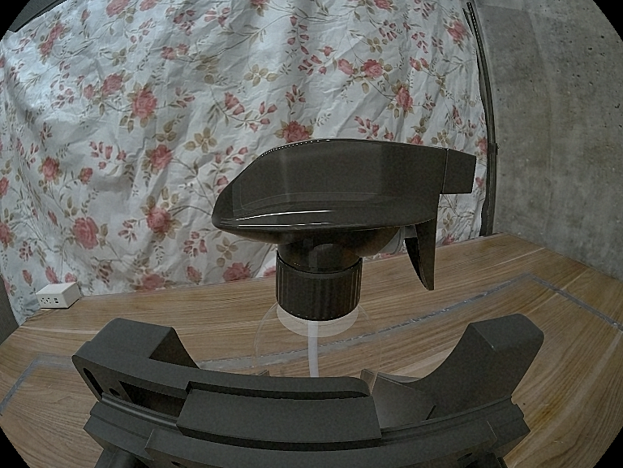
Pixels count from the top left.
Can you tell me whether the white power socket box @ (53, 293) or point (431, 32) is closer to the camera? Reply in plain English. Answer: It looks like the white power socket box @ (53, 293) is nearer.
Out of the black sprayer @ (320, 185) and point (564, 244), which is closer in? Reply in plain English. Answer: It's the black sprayer @ (320, 185).
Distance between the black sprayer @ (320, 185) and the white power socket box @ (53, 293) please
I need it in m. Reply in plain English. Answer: Estimated: 0.754 meters.
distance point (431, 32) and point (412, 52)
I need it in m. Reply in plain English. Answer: My estimate is 0.113 meters.
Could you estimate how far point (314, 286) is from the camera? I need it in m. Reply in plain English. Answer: 0.077 meters or so.
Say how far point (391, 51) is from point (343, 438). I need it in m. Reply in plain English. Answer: I'd say 0.677 meters.
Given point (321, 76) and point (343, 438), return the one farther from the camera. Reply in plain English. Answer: My answer is point (321, 76).
